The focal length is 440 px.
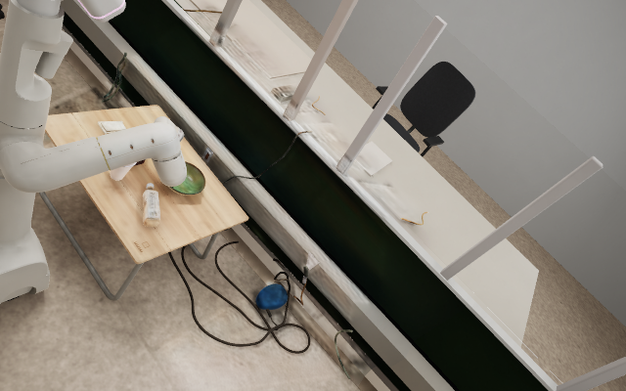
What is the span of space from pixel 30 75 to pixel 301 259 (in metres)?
1.475

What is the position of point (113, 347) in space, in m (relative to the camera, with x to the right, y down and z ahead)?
(-0.852, 0.651, 1.875)

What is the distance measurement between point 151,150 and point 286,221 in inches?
41.69

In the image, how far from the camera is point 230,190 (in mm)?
2417

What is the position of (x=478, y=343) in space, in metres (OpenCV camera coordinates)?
(0.791, 0.707, 2.090)

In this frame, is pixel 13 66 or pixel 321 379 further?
pixel 321 379

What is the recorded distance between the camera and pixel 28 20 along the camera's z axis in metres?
1.069

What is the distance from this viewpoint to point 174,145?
56.80 inches

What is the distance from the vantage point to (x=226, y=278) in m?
2.399

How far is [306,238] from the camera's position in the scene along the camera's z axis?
92.47 inches

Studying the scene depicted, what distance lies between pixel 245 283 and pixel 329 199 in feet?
2.255

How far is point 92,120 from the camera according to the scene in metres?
2.016

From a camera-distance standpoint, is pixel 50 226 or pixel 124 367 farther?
pixel 50 226

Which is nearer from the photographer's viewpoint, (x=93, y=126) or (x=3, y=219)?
(x=3, y=219)

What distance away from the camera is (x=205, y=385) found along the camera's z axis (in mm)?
1979

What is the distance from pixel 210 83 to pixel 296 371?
1.624 m

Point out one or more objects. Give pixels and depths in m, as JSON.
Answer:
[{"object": "water bottle", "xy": [148, 218], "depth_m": 1.775}]

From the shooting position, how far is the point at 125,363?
6.102 feet
